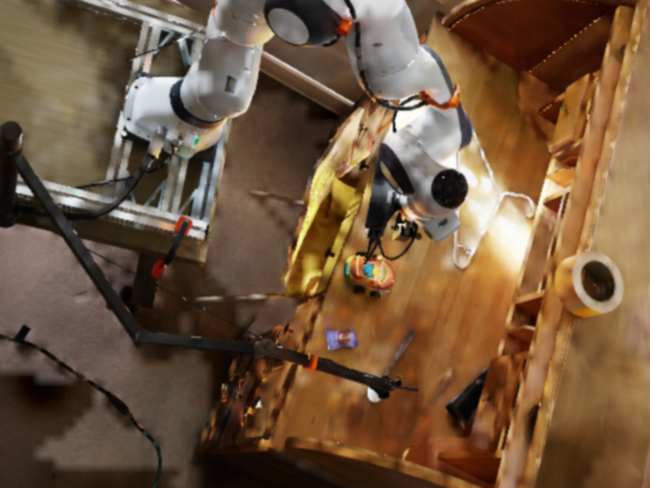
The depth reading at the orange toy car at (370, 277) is 1.8 m.
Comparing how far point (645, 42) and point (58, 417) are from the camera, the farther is point (58, 417).
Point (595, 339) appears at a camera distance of 1.5 m.
